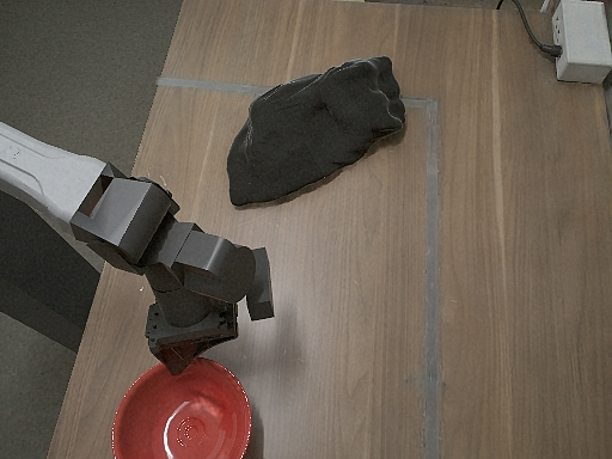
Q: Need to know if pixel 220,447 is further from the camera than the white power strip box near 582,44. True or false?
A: false
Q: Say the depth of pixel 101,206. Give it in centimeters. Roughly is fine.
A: 48 cm
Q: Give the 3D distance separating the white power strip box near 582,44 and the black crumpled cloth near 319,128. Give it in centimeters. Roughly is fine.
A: 45 cm
